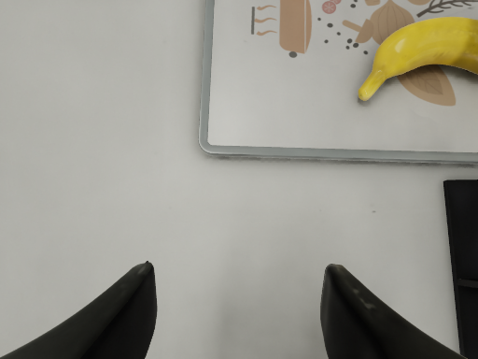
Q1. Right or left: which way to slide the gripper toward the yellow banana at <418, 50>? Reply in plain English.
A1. To center on the yellow banana, the arm must translate right.

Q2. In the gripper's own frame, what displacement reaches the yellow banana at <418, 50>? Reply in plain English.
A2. The TCP reaches the yellow banana at <418, 50> after a tool-frame translation of 134 mm right, 80 mm up and 179 mm forward.

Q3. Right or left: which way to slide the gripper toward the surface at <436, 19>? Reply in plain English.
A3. To center on the surface at <436, 19>, the arm must translate right.

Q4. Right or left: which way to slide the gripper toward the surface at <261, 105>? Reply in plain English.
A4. To center on the surface at <261, 105>, the arm must translate right.

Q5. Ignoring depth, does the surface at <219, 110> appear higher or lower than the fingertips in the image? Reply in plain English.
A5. In the image, the surface at <219, 110> appears higher than the fingertips.

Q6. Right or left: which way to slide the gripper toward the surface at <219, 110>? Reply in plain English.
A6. To center on the surface at <219, 110>, the arm must translate left.

